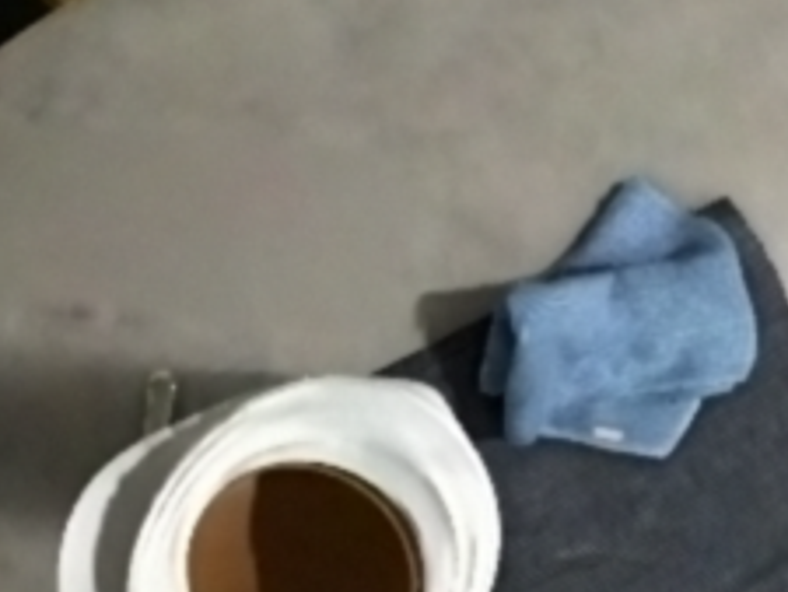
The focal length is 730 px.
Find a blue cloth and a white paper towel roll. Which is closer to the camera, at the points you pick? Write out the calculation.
Blue cloth: at (660, 264), depth ≈ 35.8 cm
White paper towel roll: at (260, 555), depth ≈ 16.0 cm
Compare the depths: 16.0 < 35.8
Answer: white paper towel roll
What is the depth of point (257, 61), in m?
0.393
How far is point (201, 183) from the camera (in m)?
0.392
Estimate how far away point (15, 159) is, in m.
0.386
